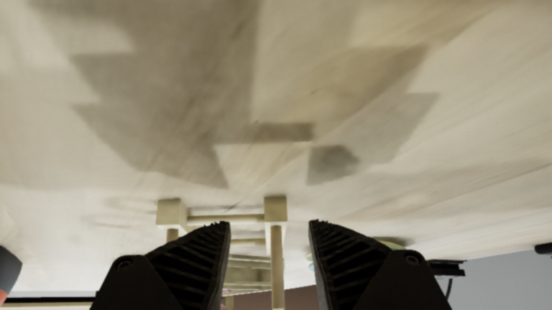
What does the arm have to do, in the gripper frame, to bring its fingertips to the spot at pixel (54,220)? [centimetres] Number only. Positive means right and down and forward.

-15.9, +4.4, +5.4

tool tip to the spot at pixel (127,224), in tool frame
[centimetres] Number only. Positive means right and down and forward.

-11.3, +6.0, +6.7

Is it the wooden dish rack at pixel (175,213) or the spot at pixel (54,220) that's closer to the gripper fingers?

wooden dish rack

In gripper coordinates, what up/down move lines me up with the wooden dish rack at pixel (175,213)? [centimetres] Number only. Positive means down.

+1.2

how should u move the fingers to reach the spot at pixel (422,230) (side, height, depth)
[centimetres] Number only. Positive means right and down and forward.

+14.7, +10.3, +10.5

